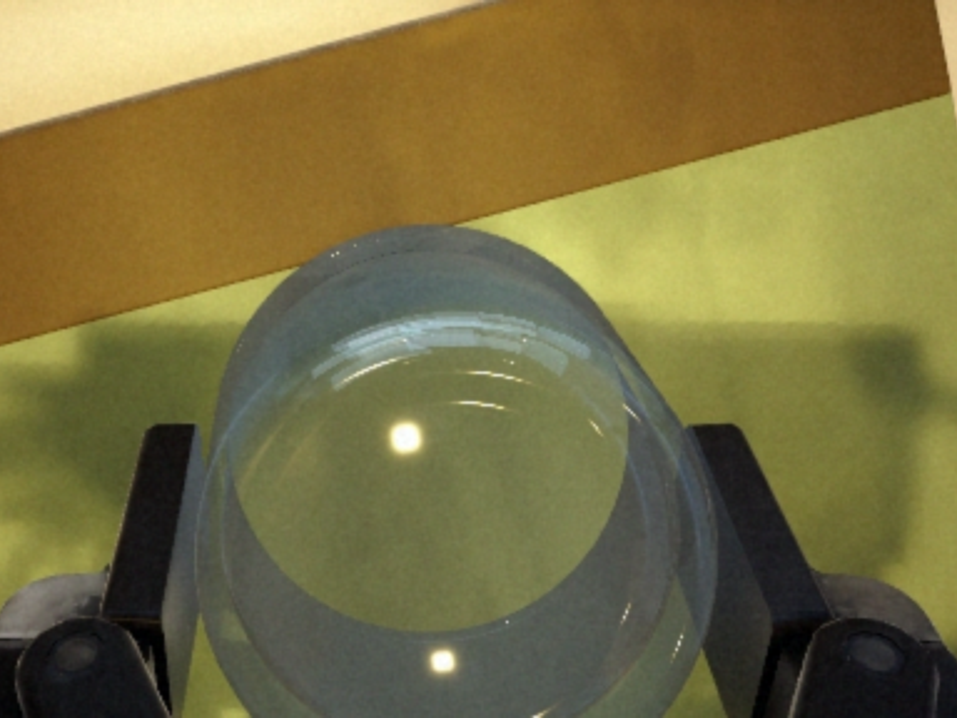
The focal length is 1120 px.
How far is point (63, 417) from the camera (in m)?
0.208
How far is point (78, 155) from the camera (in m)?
0.203
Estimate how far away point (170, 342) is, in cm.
20.7
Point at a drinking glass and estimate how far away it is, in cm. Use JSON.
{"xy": [484, 552], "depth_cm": 12.7}
